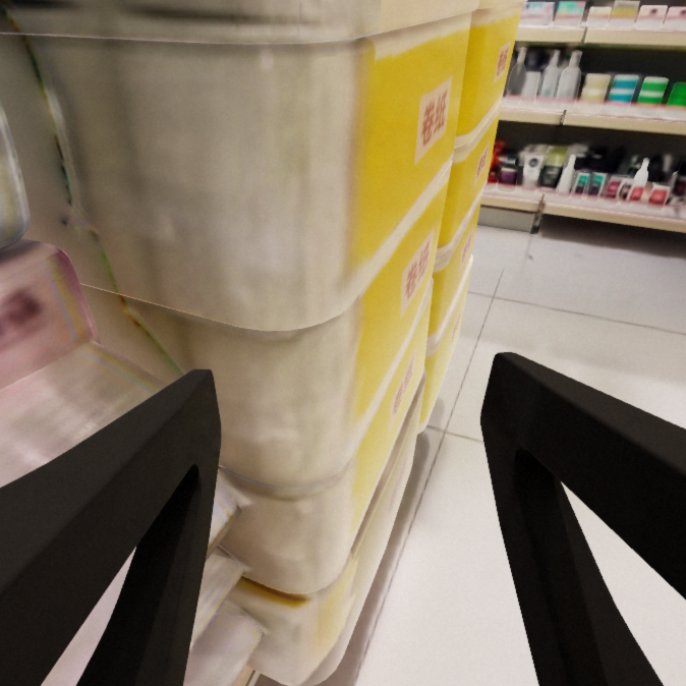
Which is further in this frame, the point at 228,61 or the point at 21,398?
the point at 21,398

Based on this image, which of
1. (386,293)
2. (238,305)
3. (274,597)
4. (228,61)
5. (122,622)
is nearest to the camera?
(122,622)

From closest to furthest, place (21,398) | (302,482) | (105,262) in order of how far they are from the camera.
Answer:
1. (21,398)
2. (105,262)
3. (302,482)

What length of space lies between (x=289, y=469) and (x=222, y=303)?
0.409ft

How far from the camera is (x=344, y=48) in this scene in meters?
0.190

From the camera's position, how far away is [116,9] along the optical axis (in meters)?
0.180

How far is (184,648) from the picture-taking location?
64 mm

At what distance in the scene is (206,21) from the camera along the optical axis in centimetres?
17.1

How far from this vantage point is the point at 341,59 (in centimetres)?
19.0

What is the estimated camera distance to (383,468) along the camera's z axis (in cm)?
49.0

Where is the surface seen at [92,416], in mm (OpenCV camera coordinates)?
(-117, 34, 228)

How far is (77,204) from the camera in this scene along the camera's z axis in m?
0.246

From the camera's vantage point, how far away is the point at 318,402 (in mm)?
289

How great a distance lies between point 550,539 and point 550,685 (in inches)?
0.65

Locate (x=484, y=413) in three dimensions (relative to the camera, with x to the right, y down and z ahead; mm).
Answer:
(23, 11, 81)

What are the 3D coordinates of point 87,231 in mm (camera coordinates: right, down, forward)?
(-132, -57, 254)

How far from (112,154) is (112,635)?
0.705 feet

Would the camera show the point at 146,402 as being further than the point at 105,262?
No

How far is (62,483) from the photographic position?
0.134 ft

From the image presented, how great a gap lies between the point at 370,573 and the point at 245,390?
358mm

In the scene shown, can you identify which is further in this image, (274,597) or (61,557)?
(274,597)

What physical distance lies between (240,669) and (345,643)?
0.130 metres

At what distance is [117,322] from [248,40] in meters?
0.183
